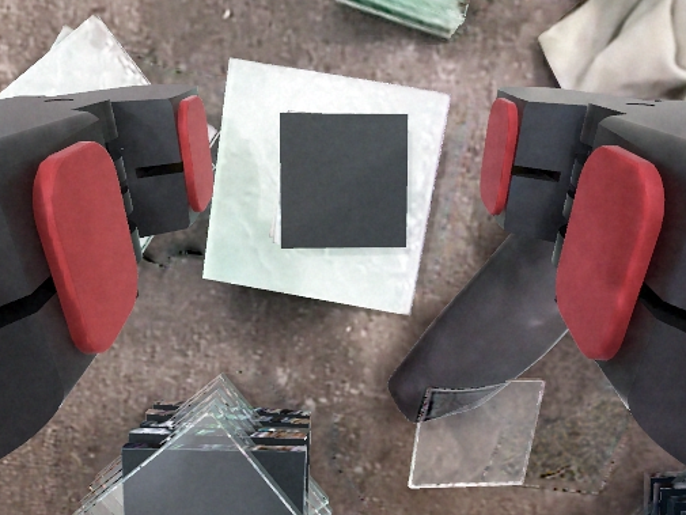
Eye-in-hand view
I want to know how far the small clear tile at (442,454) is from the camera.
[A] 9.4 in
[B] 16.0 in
A
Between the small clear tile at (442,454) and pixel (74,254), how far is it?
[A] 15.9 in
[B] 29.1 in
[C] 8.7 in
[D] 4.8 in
C
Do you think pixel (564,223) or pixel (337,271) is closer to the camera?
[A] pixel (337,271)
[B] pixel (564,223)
B
